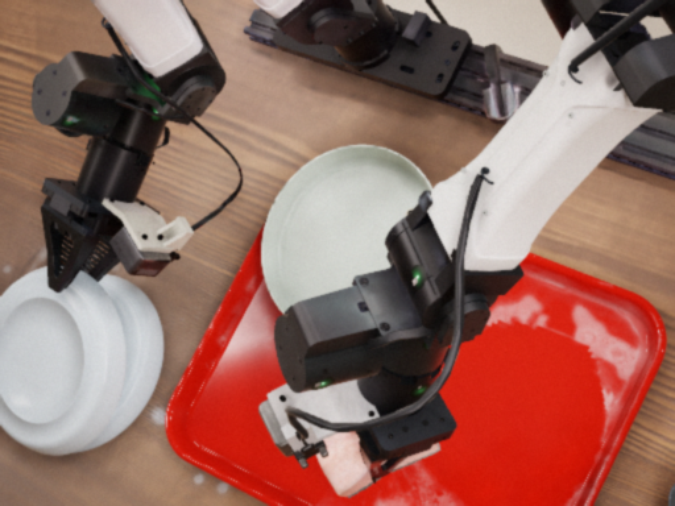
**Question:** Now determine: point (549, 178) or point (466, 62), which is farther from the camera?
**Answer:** Point (466, 62).

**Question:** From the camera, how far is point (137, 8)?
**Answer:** Approximately 1.27 meters.

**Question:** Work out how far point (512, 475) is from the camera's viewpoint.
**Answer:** Approximately 1.30 meters.

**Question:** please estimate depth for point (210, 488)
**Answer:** Approximately 1.41 meters.

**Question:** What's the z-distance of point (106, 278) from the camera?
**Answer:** Approximately 1.51 meters.

